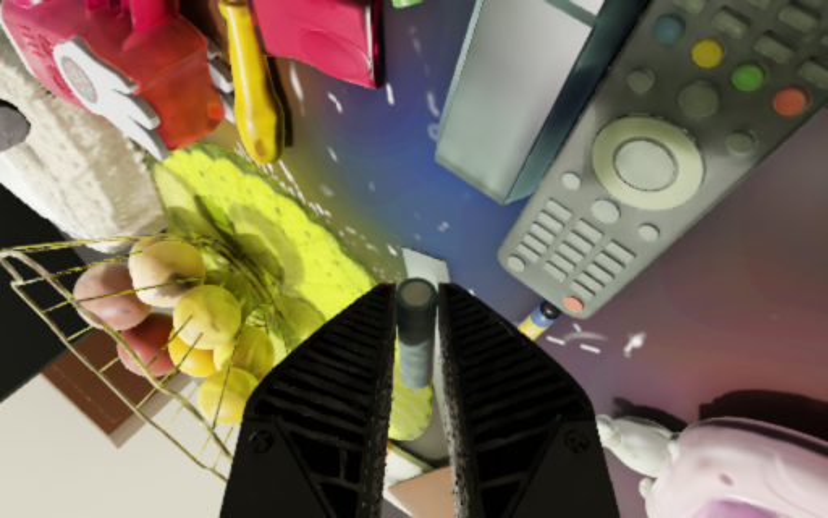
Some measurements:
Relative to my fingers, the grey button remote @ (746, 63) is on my right.
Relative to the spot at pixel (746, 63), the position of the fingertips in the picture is lower.
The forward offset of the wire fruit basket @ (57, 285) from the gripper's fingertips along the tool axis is 135 mm.
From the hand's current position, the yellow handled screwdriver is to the left.
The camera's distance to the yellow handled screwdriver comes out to 277 mm.
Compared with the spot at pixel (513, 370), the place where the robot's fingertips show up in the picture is higher.
